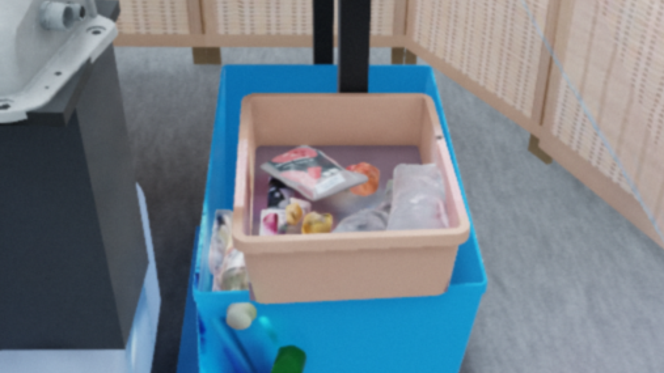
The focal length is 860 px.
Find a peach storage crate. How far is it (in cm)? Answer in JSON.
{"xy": [417, 266], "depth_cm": 100.3}
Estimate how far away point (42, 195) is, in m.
0.793
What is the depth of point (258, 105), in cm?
117.8
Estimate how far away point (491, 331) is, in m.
1.486
